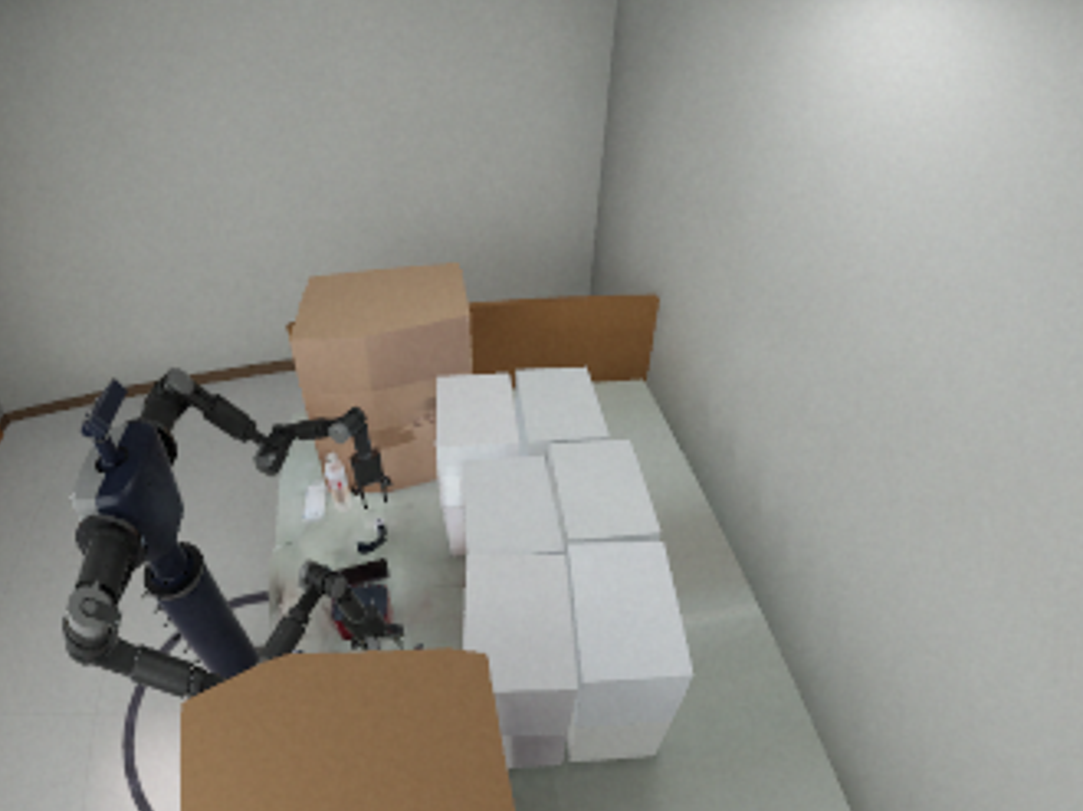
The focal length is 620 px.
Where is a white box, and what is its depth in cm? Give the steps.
Location: (474, 408)
Edges: (437, 441), (517, 441)
Span in pixels = 517 - 437 = 80 px
Real span: about 21.4 cm
Depth = focal length * real span / span in pixels = 620 * 21.4 / 80 = 165.8 cm
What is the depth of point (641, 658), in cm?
119.8
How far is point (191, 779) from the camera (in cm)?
76.3
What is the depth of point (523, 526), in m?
1.47
